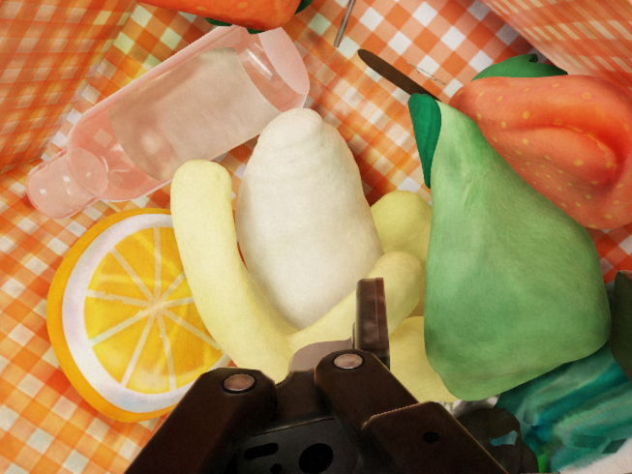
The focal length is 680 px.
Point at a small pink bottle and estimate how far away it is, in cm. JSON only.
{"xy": [219, 100], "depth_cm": 18.1}
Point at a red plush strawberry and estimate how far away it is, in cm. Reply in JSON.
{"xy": [611, 156], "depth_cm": 14.5}
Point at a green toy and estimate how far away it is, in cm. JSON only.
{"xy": [524, 268], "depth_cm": 15.7}
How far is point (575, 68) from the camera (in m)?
0.174
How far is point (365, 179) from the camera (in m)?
0.220
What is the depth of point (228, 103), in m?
0.181
